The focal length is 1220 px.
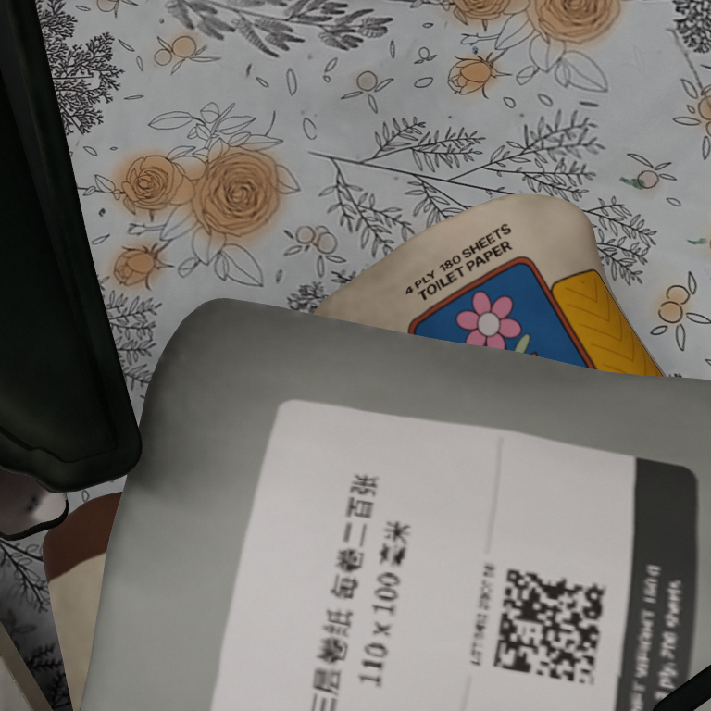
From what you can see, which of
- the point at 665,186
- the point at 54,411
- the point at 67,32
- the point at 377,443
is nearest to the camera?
the point at 54,411

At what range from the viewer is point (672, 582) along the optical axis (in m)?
0.19

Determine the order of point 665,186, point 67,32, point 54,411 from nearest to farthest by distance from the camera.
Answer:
point 54,411 < point 665,186 < point 67,32

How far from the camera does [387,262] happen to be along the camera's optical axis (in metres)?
0.42

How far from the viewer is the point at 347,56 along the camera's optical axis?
0.56 m

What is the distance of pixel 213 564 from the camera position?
0.19m

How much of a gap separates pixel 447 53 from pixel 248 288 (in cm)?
13.9

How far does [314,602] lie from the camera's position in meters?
0.19

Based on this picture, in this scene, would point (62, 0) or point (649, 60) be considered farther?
point (62, 0)

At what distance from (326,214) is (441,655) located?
1.242 ft

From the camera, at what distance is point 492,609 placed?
0.604 ft

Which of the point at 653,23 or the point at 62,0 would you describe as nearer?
the point at 653,23

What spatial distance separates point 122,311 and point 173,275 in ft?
0.09

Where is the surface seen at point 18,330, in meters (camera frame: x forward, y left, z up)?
(0.168, 0.046, 0.004)

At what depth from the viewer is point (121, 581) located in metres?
0.19

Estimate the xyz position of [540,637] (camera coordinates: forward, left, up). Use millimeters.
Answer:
(183, -28, -42)

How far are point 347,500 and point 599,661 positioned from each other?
4.5 cm

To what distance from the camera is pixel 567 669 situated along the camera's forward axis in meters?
0.18

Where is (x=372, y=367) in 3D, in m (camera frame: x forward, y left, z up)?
(0.213, -0.003, -0.002)

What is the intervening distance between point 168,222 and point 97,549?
0.19 meters

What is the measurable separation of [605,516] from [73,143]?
436 millimetres

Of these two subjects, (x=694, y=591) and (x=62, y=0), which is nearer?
(x=694, y=591)

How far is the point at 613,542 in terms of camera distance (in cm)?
18.9
